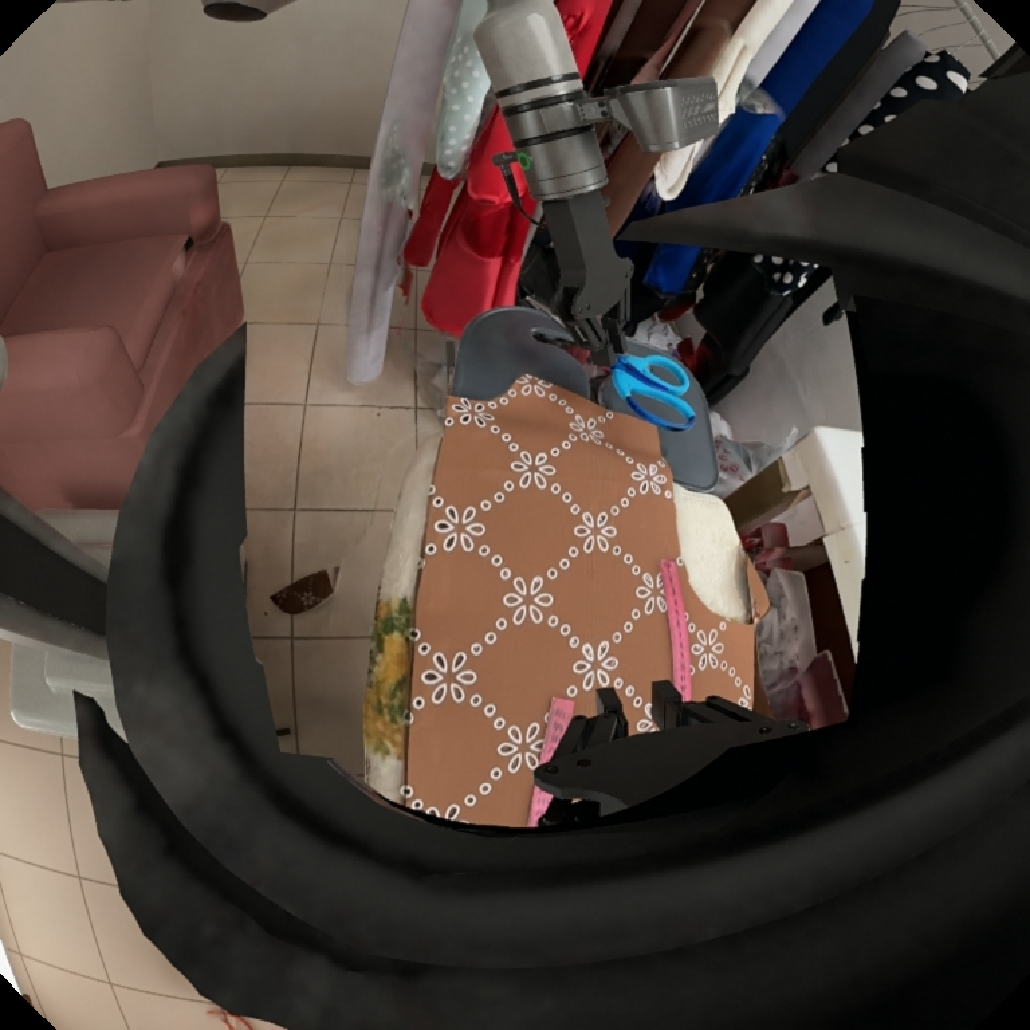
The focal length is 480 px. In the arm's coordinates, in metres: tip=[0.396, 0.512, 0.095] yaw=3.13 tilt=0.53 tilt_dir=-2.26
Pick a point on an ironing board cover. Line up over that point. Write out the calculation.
Ironing board cover: pixel (396, 723)
Going straight down, the gripper lands at: (529, 708)
Error right in the picture: about -0.092 m
Error up in the picture: about -0.006 m
Picture right, in the arm's axes = (cos(yaw), sin(yaw)) = (cos(3.13), sin(3.13)) = (-1.000, 0.012)
Picture up, in the arm's axes = (-sin(yaw), cos(yaw)) = (-0.012, -1.000)
Move = error right * picture right + error up * picture up = -0.092 * (-1.000, 0.012) + (-0.006) * (-0.012, -1.000) = (0.092, 0.005) m
Goal = tip + move = (0.396, 0.512) + (0.092, 0.005) = (0.488, 0.517) m
Length of the move = sqrt(0.092^2 + 0.005^2) = 0.092 m
Lined up before the move (within 0.02 m)? 0.092 >= 0.02, so no
